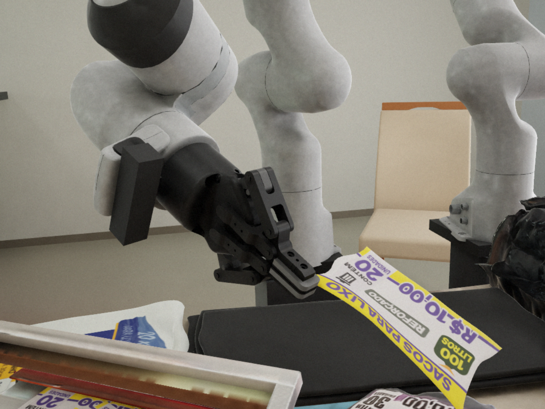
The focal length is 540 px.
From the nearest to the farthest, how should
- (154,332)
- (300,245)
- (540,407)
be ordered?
(540,407), (154,332), (300,245)

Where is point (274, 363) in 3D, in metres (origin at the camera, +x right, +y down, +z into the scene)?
(0.003, 0.191, 0.656)

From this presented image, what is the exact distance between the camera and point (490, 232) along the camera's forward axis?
108.2 cm

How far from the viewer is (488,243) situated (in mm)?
1079

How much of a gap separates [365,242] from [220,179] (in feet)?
5.885

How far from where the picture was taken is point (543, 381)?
2.121 ft

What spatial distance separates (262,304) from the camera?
1.053 metres

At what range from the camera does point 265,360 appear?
0.663 metres

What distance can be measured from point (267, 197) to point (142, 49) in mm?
175

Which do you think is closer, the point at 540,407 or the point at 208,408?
the point at 208,408

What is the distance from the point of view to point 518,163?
3.433ft

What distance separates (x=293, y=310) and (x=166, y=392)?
1.206 ft

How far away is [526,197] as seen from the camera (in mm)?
1068

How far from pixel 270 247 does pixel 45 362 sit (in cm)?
23.4

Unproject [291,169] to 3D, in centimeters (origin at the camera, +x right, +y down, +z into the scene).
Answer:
(3.4, -6.2, 96.0)

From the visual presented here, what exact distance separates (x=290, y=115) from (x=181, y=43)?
52.1cm

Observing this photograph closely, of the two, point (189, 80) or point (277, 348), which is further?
point (277, 348)

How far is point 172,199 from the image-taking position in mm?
493

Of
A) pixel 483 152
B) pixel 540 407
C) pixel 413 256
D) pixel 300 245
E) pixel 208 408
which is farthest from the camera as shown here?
pixel 413 256

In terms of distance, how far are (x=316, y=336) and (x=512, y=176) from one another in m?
0.574

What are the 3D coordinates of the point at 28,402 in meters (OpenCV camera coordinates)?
(-0.233, 0.189, 0.521)

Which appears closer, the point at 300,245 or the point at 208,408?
the point at 208,408

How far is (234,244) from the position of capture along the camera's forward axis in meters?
0.477
